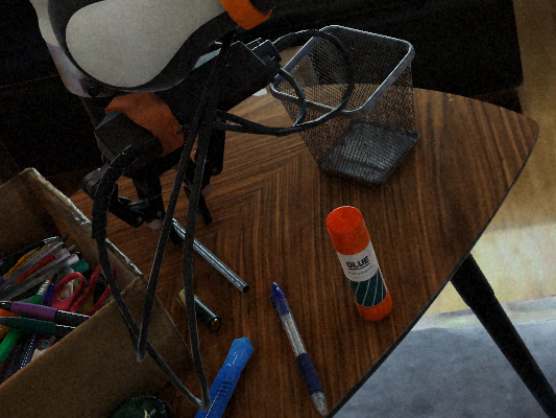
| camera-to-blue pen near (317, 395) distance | 30.3 inches |
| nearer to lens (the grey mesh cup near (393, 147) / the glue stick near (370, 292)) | the glue stick |
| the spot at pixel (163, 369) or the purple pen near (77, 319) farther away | the purple pen near (77, 319) |
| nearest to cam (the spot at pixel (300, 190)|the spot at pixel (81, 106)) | the spot at pixel (300, 190) |
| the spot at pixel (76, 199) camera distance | 40.5 inches |
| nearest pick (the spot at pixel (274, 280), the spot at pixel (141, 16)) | the spot at pixel (141, 16) |
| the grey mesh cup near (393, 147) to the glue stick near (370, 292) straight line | 7.7 inches |
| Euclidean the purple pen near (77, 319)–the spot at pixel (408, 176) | 12.2 inches |
